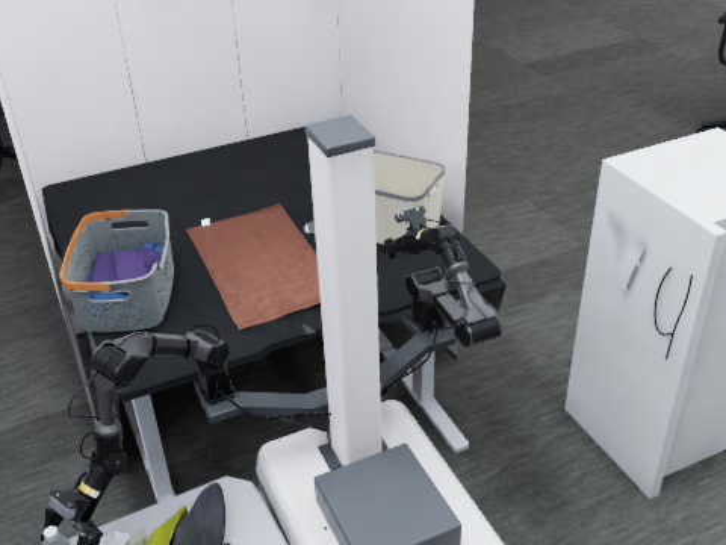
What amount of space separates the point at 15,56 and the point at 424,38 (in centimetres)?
138.3

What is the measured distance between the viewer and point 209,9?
3.120 m

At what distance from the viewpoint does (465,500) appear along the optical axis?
2167mm

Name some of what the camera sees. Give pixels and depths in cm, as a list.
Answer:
- grey perforated laundry basket [71, 274]: 244.4 cm
- dark grey cloth [204, 512]: 211.5 cm
- brown towel [279, 282]: 263.5 cm

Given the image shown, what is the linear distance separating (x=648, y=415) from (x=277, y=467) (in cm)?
122.6

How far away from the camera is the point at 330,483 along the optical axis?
6.908ft

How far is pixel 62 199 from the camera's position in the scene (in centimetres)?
308.7

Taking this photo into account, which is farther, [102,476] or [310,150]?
[102,476]

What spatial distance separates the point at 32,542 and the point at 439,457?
141.6 centimetres

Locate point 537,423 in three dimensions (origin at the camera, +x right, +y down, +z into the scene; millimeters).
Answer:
(640, 551, 3151)

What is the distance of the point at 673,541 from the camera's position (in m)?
2.719

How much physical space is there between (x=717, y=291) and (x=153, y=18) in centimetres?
208.6

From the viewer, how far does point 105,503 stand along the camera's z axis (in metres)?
2.903

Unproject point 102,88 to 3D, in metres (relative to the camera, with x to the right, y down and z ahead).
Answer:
(-0.941, -0.662, 3.100)

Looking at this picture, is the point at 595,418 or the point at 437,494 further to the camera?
the point at 595,418

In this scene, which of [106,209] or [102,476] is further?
[106,209]

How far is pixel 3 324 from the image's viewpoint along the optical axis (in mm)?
3707

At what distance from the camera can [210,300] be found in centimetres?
257.4
